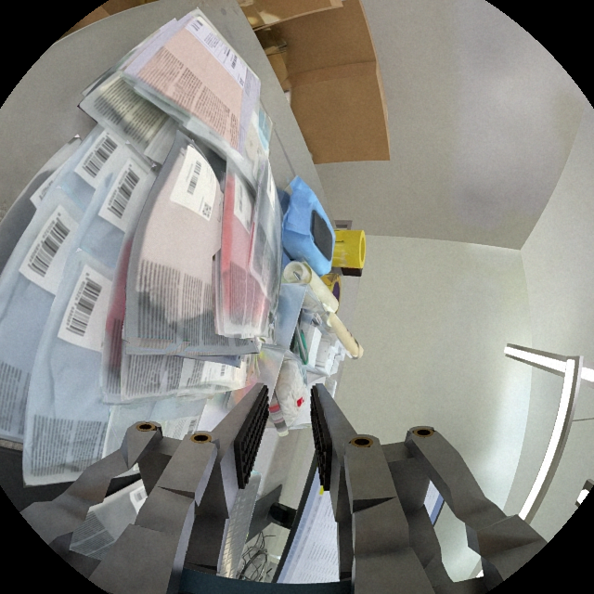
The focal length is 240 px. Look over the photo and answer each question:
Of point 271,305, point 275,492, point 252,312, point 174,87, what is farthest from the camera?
point 275,492

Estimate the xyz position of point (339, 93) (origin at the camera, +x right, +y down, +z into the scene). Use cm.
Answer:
(21.2, -102.3, 90.2)

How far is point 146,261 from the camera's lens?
13.4 cm

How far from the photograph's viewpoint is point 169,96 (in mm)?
136

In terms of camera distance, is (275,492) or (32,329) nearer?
(32,329)

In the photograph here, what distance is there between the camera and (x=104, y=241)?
0.12 metres

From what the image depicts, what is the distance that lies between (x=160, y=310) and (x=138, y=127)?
15.6cm

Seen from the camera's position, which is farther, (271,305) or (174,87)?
(271,305)

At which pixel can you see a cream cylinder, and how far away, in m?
(341, 334), 0.475 m

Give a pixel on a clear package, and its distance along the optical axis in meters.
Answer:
[183,266], 0.162 meters

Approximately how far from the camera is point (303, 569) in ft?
1.07

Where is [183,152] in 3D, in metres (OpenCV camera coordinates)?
(-0.087, -0.111, 0.149)

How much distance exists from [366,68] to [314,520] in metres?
1.79

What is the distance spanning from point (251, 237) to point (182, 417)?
21.6 centimetres

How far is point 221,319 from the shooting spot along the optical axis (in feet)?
0.66

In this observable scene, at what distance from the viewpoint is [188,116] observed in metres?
0.16

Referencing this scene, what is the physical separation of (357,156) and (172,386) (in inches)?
59.14

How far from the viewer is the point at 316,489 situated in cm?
41.7

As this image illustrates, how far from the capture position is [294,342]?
0.43m
